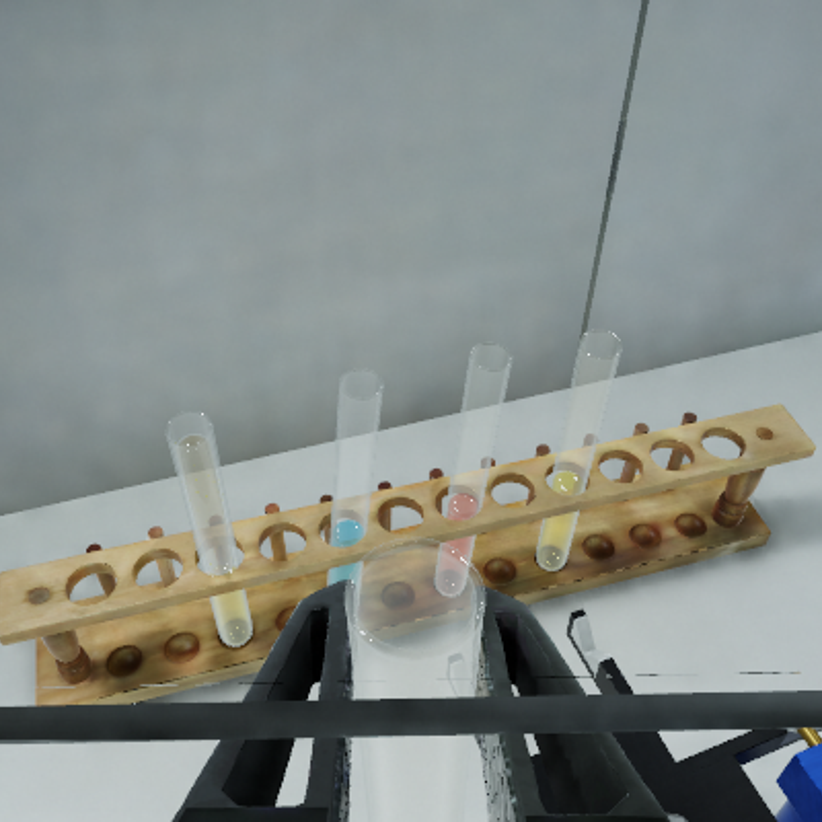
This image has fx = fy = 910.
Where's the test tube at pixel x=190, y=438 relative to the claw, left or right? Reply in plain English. Pretty sure it's left.
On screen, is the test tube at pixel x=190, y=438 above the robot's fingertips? Yes.
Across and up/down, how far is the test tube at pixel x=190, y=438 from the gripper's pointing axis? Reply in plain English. It's 3.4 inches left and 2.2 inches down.
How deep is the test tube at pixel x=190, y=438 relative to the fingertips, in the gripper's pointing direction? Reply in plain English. Around 8.1 inches forward.
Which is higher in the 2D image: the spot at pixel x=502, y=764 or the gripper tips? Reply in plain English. The gripper tips are higher in the 2D image.
